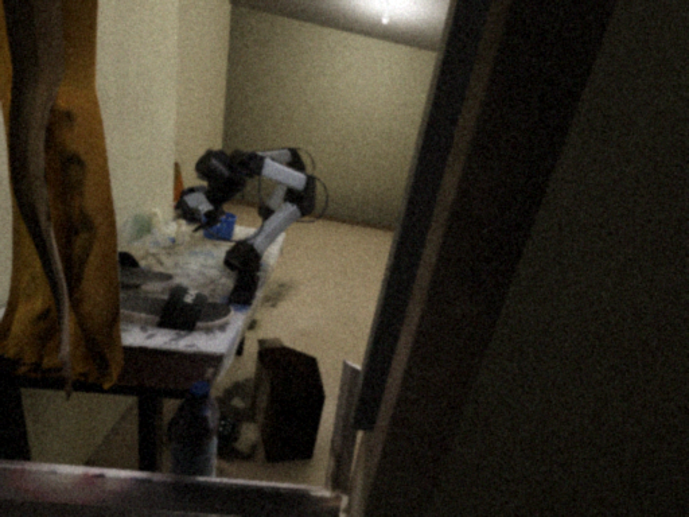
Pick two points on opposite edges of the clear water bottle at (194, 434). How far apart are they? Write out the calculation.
Real size: about 7.5 cm
Opposite edges: (172, 433), (216, 436)
Apparent size = sqrt((216 - 172)^2 + (436 - 433)^2) = 44 px
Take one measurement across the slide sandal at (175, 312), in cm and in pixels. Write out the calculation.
Real size: about 11.1 cm
Opposite edges: (173, 329), (180, 284)
Apparent size = sqrt((180 - 173)^2 + (329 - 284)^2) = 46 px
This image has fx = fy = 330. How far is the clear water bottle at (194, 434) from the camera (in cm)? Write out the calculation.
Distance = focal length * real size / apparent size = 330 * 7.5 / 44 = 56.2 cm
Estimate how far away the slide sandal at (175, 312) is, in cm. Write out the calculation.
Distance = focal length * real size / apparent size = 330 * 11.1 / 46 = 79.6 cm
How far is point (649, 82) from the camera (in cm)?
36.6
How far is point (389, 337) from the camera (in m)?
0.440
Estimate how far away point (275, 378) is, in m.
1.311
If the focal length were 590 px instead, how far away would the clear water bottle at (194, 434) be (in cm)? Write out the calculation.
Distance = focal length * real size / apparent size = 590 * 7.5 / 44 = 100.6 cm
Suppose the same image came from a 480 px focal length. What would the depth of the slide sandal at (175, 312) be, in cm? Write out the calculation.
Distance = focal length * real size / apparent size = 480 * 11.1 / 46 = 115.8 cm
